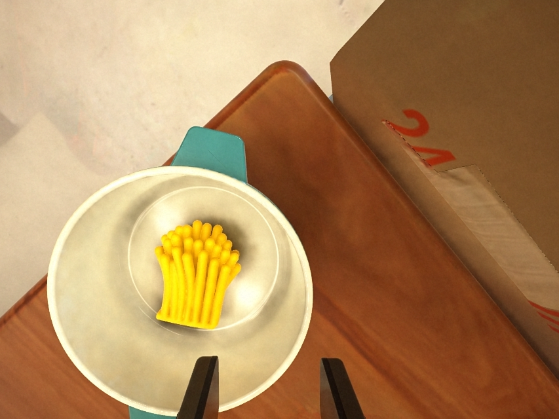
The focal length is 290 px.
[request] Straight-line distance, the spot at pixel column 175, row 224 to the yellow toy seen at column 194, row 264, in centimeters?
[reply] 3.2 centimeters.
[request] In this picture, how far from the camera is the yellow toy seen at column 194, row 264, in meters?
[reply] 0.171 meters.
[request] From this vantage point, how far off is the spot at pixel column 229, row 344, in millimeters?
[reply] 192 millimeters.
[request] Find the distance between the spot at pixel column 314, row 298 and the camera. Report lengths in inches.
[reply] 8.0 inches.
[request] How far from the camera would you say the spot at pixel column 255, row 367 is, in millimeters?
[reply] 158 millimeters.
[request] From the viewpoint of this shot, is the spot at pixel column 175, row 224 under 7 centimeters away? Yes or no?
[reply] No.
